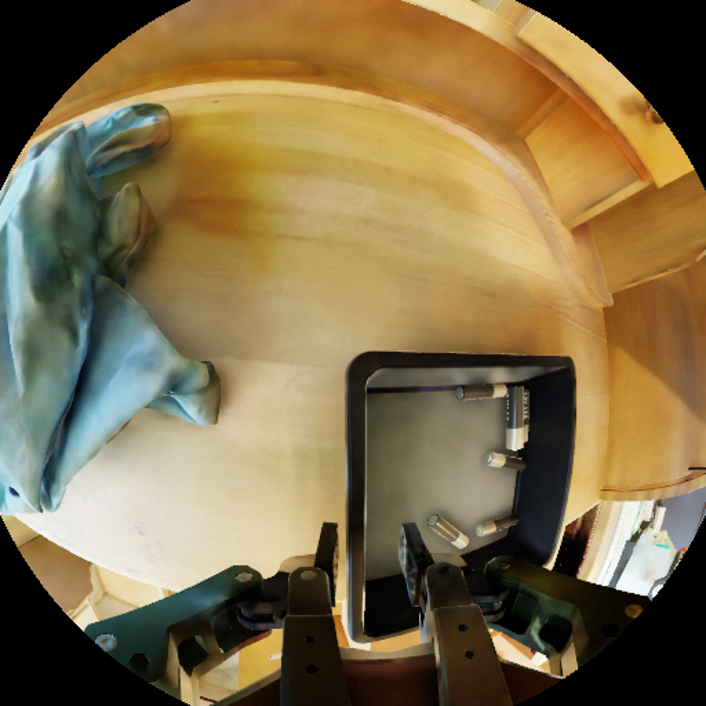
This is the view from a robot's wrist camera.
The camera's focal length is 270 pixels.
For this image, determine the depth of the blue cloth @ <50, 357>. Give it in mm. 56 mm
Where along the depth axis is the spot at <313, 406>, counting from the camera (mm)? 153 mm
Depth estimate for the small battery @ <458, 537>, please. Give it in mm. 150 mm
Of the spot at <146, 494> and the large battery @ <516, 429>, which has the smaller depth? the spot at <146, 494>
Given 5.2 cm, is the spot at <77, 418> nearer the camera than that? no
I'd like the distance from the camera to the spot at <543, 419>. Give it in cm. 16.8 cm
